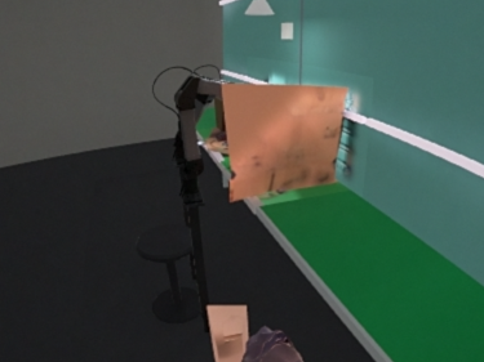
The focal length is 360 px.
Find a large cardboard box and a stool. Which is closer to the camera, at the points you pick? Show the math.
Large cardboard box: pixel (260, 138), depth ≈ 125.6 cm
Stool: pixel (180, 299), depth ≈ 187.3 cm
Comparison: 125.6 < 187.3
Closer: large cardboard box
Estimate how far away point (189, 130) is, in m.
1.290
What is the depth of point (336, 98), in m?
1.324
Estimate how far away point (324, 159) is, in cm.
145.0
